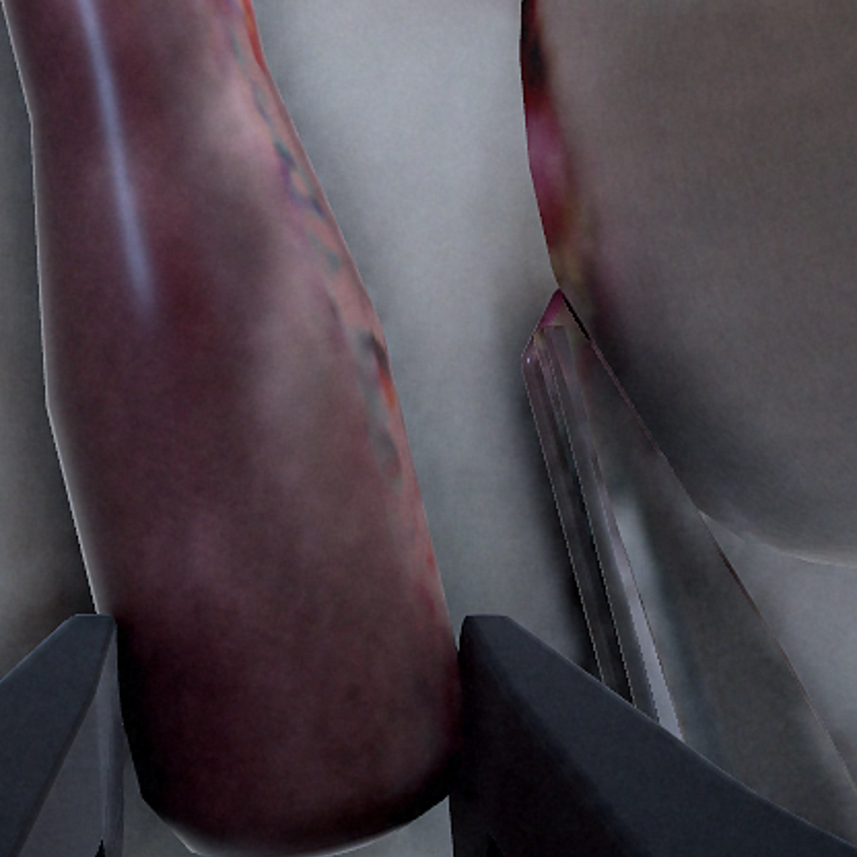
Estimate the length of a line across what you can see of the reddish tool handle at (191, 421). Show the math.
Actual size ≈ 2.1 cm
Edge pixels: (58, 453), (393, 375)
Apparent size = √((393 − 58)² + (453 − 375)²) = 344 px
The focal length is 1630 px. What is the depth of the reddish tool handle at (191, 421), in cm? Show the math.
Depth = focal length × actual size ÷ apparent size = 1630 × 2.1 ÷ 344 = 10.0 cm
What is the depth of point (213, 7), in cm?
9.7
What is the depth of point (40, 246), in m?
0.10
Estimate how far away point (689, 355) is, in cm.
11.5
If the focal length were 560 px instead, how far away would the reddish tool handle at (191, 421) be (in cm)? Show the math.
Depth = focal length × actual size ÷ apparent size = 560 × 2.1 ÷ 344 = 3.4 cm
